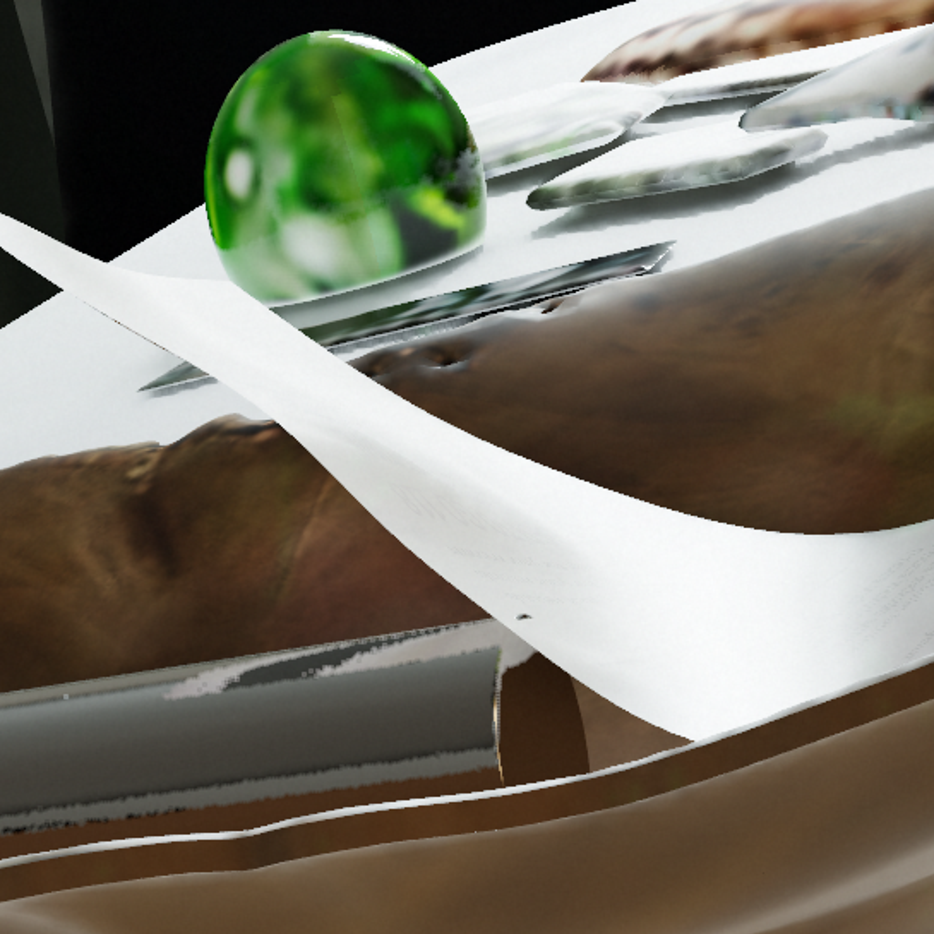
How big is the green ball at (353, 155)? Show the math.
Actual size ~ 6.1 cm
Endpoints: (204, 196), (467, 124)
Size in the image = sqrt((467 - 204)**2 + (196 - 124)**2) = 273 px
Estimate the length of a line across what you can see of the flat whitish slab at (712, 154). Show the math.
Actual size ~ 7.0 cm
Endpoints: (531, 191), (824, 132)
Size in the image = sqrt((824 - 531)**2 + (191 - 132)**2) = 299 px
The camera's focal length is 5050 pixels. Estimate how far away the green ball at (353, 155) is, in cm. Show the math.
Depth = focal length * actual size / size in the image = 5050 * 6.1 / 273 = 112.8 cm
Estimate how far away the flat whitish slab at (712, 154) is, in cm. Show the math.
Depth = focal length * actual size / size in the image = 5050 * 7.0 / 299 = 118.2 cm
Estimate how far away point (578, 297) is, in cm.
61.1
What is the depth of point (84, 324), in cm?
122.1
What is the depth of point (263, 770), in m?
0.49
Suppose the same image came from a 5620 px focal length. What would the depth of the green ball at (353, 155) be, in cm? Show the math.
Depth = focal length * actual size / size in the image = 5620 * 6.1 / 273 = 125.6 cm
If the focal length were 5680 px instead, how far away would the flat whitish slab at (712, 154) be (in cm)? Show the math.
Depth = focal length * actual size / size in the image = 5680 * 7.0 / 299 = 133.0 cm
